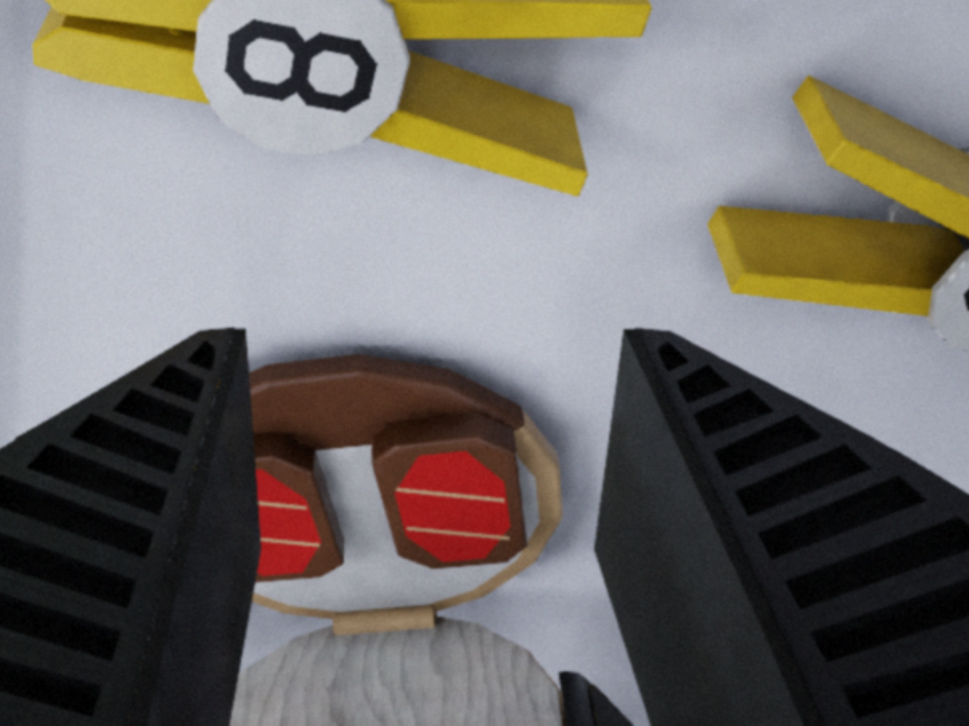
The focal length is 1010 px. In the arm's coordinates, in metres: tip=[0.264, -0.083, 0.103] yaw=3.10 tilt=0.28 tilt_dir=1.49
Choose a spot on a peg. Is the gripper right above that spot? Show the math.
Peg: pixel (854, 259)
Going straight down, the gripper lands at: (418, 91)
Gap right in the image ≈ 0.068 m
Gap up in the image ≈ -0.021 m
Image right, in the arm's axes = (cos(yaw), sin(yaw)) = (cos(3.10), sin(3.10)) = (-0.999, 0.042)
Image up, in the arm's axes = (-sin(yaw), cos(yaw)) = (-0.042, -0.999)
Move = gap right * image right + gap up * image up = 0.068 * (-0.999, 0.042) + (-0.021) * (-0.042, -0.999) = (-0.067, 0.024) m
Goal = tip + move = (0.264, -0.083) + (-0.067, 0.024) = (0.197, -0.059) m
Length of the move = sqrt((-0.067)^2 + 0.024^2) = 0.071 m
Lined up (within 0.02 m)? 0.071 >= 0.02, so no
